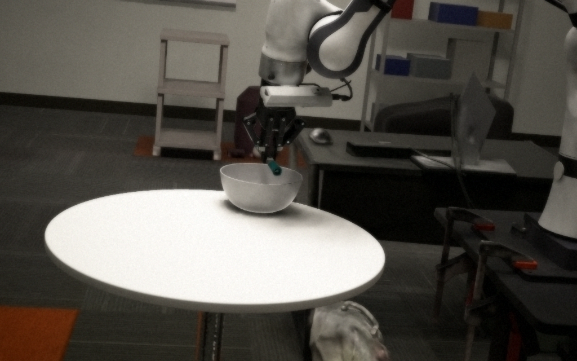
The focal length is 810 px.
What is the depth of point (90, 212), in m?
1.52
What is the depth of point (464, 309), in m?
3.16
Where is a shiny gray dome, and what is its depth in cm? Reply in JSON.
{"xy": [317, 135], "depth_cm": 271.8}
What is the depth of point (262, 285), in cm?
125.8
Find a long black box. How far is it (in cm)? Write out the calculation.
Position in the image: (353, 150)
Edges: (346, 148), (450, 153)
Size in the image = √((450 − 346)² + (153 − 148)²) = 104 px
Real size ≈ 34.9 cm
Depth = focal length × real size / size in the image = 810 × 34.9 / 104 = 271.8 cm
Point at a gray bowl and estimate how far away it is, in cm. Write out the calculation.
Position in the image: (256, 182)
Edges: (222, 184), (297, 191)
Size in the image = √((297 − 222)² + (191 − 184)²) = 75 px
Real size ≈ 15.3 cm
Depth = focal length × real size / size in the image = 810 × 15.3 / 75 = 165.2 cm
